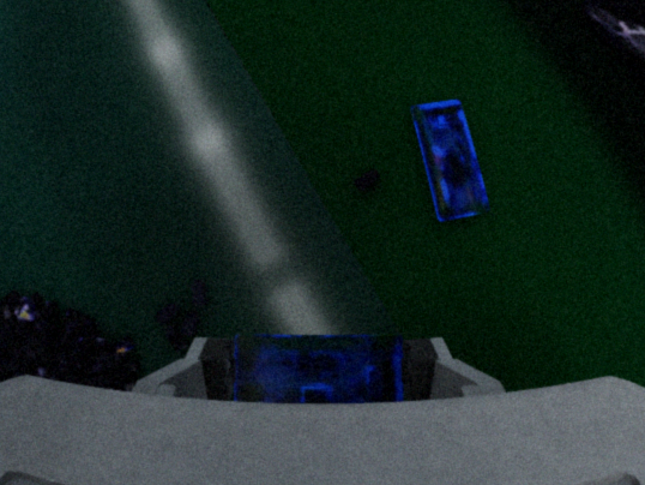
The side-to-side move that centers the gripper on the black rectangular slab at 640,33 is 22 cm to the right.
For the arm to point straight at the black rectangular slab at 640,33, its up/down shift in the gripper's own frame is 15 cm up.
In the gripper's forward direction, the gap from the tips to the black rectangular slab at 640,33 measures 10 cm.
